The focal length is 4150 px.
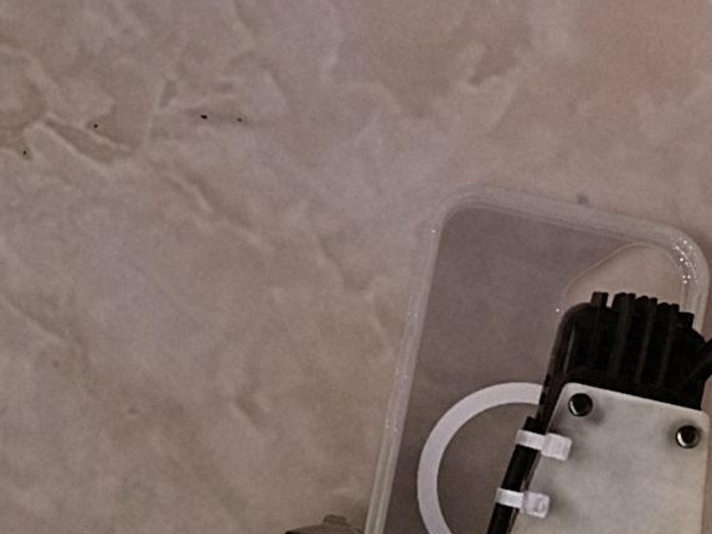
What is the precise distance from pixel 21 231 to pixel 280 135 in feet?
0.241

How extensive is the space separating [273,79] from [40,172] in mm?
67

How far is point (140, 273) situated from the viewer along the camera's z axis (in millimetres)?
1083

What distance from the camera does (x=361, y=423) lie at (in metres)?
1.084

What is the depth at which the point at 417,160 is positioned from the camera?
1100 millimetres

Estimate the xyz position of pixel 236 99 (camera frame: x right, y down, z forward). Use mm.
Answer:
(-32, -44, 1096)

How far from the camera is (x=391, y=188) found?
3.601 ft

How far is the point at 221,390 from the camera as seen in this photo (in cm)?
108.0

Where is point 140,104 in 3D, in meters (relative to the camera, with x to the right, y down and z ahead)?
(-0.056, -0.043, 1.092)

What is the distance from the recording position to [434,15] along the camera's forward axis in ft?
3.639

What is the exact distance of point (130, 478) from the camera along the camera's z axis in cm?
107.1

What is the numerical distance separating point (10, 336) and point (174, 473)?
55 millimetres

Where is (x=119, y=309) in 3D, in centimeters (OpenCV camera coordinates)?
(-6.1, 1.1, 108.0)

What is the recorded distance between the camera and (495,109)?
1.106 metres

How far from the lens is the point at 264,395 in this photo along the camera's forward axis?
3.547 ft
